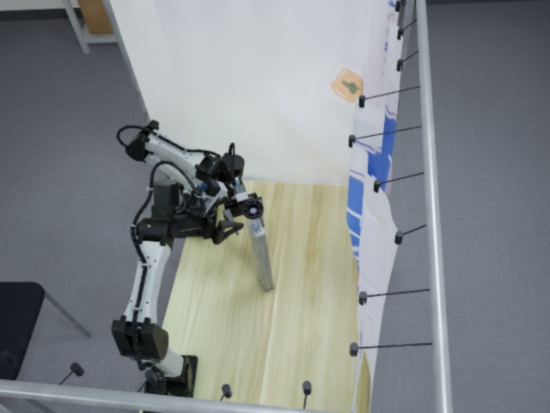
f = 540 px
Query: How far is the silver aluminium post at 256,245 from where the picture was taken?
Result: Approximately 4.9 feet.
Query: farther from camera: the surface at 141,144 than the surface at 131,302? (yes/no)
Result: yes
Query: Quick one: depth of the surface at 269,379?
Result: About 5.0 feet from the camera.
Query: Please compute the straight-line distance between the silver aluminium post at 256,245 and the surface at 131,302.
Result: approx 1.4 feet
